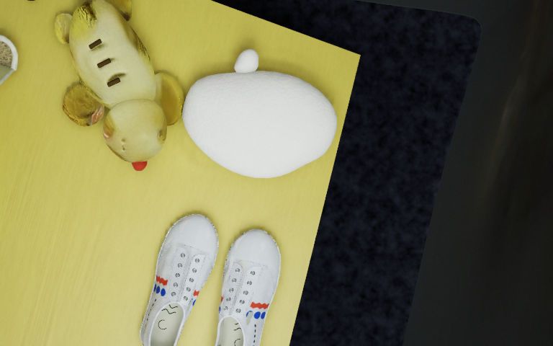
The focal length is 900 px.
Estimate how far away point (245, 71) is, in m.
1.47
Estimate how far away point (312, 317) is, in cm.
224.2
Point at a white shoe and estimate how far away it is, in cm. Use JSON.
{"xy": [196, 256], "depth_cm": 146.3}
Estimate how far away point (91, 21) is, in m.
1.47
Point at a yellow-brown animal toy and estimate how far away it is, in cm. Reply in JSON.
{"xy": [119, 49], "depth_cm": 146.0}
